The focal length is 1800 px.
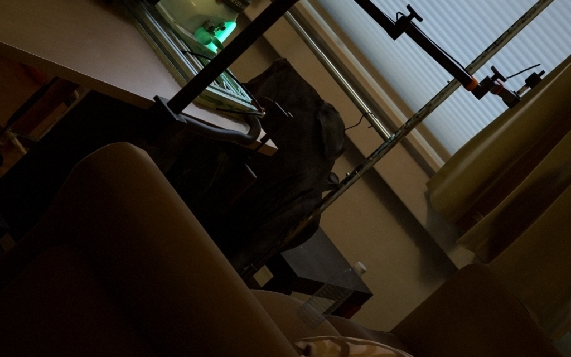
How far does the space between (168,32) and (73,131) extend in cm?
46.6

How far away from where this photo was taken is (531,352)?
4.859 metres

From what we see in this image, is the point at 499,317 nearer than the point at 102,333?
No

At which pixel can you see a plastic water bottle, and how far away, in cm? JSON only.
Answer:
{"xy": [336, 286], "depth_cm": 411.7}

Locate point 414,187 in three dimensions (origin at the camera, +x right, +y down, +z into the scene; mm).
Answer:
(388, 26, 5394)

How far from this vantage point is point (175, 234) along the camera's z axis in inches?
119.66

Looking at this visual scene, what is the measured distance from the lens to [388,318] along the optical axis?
5460 millimetres

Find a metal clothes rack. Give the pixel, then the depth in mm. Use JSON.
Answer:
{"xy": [361, 168], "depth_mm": 4496}

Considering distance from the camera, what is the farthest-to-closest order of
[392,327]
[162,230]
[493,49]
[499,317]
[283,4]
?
1. [392,327]
2. [499,317]
3. [493,49]
4. [283,4]
5. [162,230]

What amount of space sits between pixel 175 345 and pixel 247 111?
107.7cm

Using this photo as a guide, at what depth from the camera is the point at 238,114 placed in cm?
398.0

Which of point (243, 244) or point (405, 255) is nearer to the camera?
point (243, 244)

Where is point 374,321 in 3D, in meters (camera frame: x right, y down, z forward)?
(0.273, 0.434, 5.475)

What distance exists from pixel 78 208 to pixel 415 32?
2.841ft

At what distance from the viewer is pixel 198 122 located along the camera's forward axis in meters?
3.728

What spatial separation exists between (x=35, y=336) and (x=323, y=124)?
1.529 metres

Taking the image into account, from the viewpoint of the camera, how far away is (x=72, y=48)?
337.6 cm

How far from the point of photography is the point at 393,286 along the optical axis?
5465mm

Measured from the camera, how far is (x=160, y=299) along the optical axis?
9.913 ft
